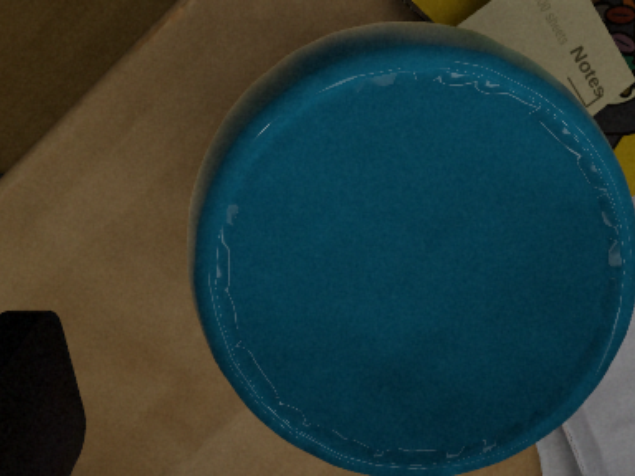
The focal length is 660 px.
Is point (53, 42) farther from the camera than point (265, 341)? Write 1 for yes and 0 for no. 1
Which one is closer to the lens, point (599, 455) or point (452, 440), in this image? I'd say point (452, 440).
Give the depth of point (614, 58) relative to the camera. The camera is 20.6 cm from point (614, 58).
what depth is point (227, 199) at The depth is 6.9 cm.
